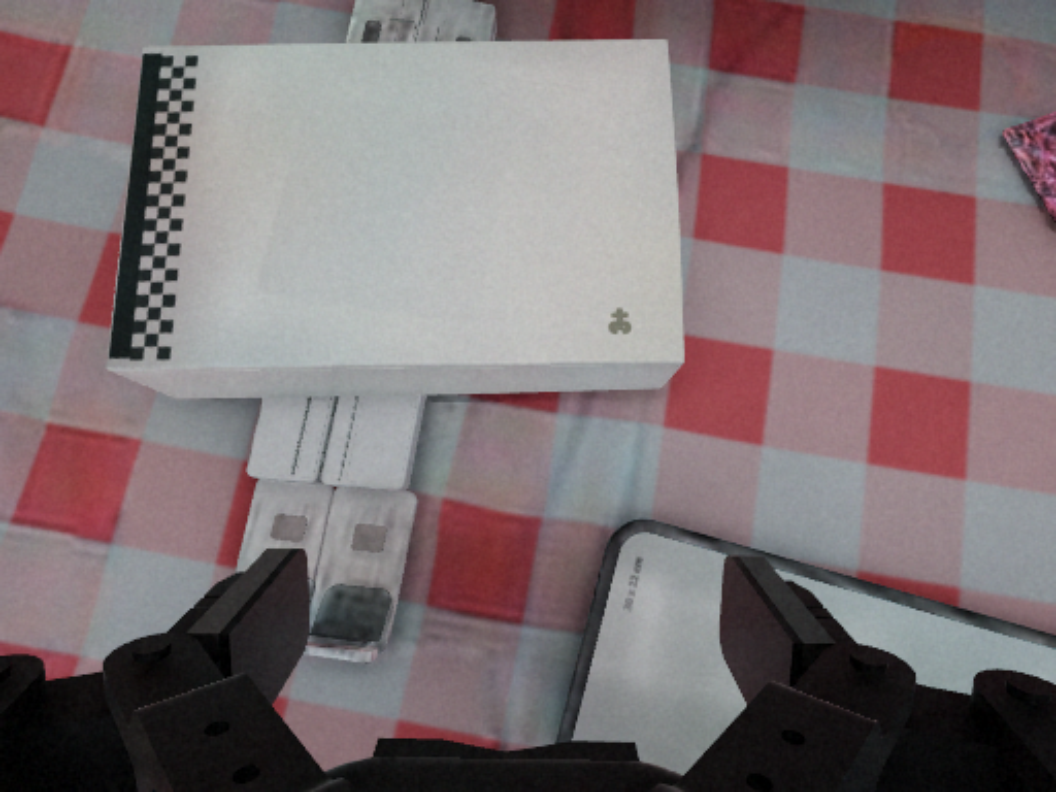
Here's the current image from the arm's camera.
[INFO] the white box real-world length: 18.6cm.
[INFO] the white box span across: 12.4cm.
